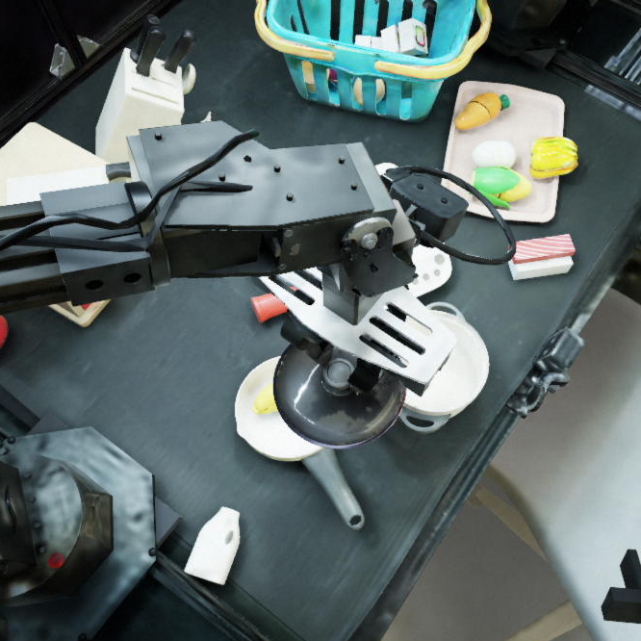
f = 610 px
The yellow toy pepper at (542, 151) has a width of 5.5 centimetres.
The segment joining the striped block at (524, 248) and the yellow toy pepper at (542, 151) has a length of 14.1 centimetres.
